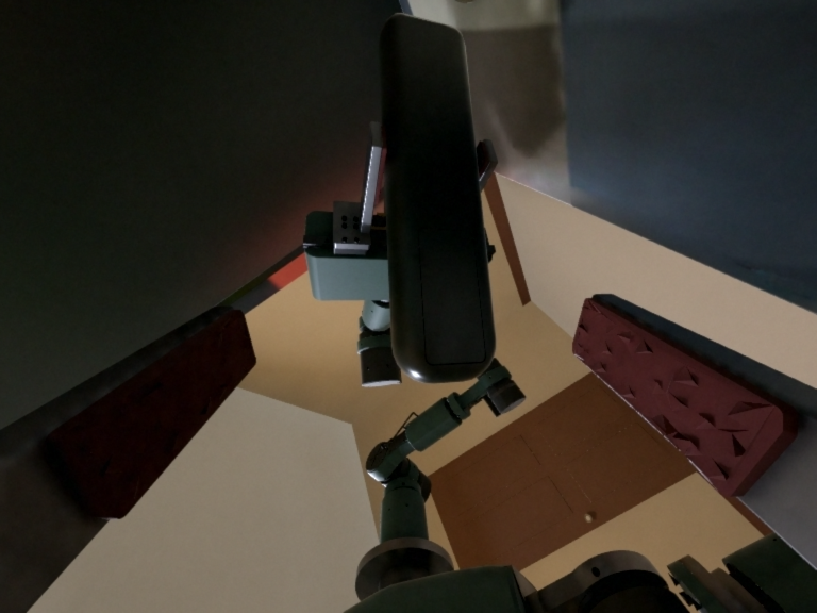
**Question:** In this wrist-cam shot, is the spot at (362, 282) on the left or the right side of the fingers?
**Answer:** left

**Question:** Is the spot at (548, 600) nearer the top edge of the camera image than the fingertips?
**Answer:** no

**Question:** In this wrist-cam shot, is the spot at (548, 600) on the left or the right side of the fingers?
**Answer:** right

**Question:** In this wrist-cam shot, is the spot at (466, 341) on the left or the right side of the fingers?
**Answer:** right

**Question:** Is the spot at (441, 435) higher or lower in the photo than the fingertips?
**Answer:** lower

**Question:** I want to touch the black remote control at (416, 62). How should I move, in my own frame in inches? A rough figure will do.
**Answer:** right 0 inches, then up 4 inches, then forward 5 inches

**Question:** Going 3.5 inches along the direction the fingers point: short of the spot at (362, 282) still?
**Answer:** yes

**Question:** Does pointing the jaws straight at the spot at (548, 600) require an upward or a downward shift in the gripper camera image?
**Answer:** down

